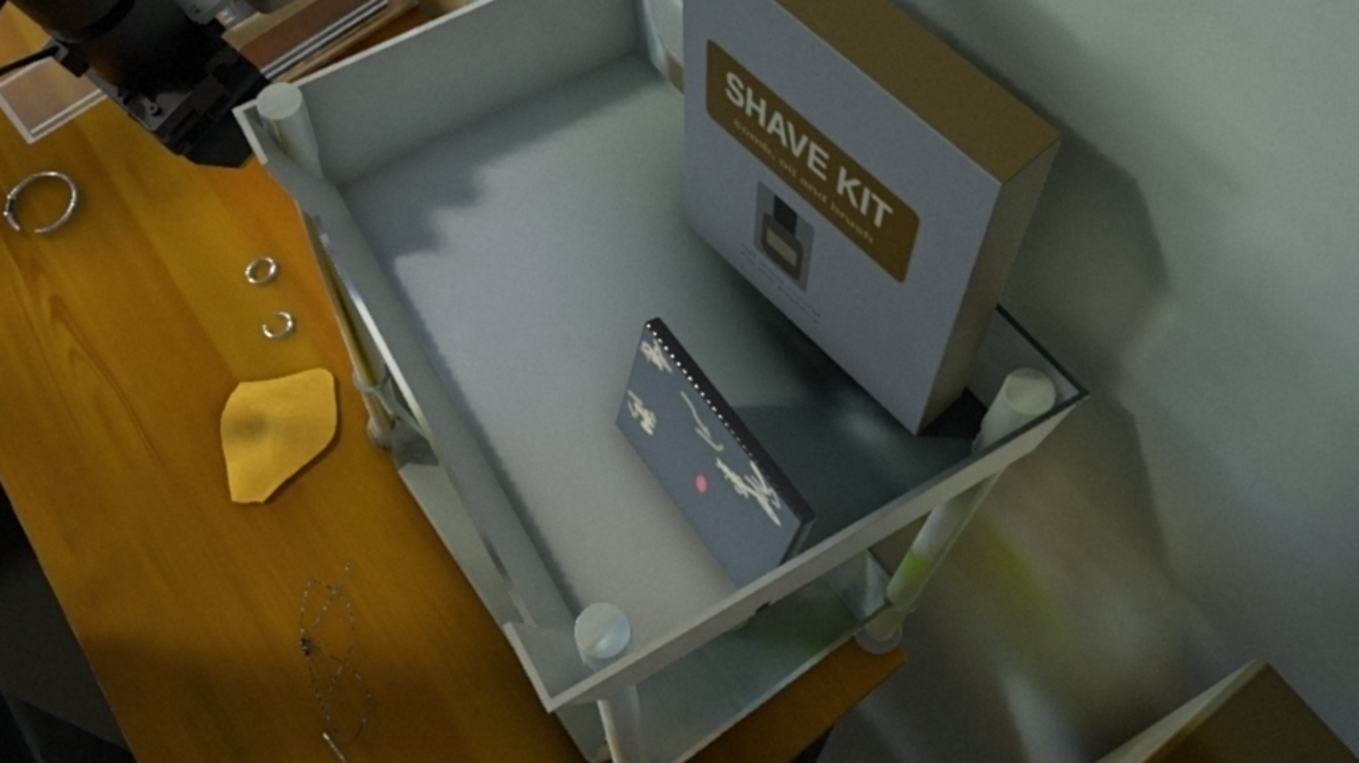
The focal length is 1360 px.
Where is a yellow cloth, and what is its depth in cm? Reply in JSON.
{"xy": [277, 446], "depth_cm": 82.5}
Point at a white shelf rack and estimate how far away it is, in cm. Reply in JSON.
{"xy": [419, 164], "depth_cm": 61.3}
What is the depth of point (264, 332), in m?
0.87
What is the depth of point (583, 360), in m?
0.56
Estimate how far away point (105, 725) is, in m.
1.48
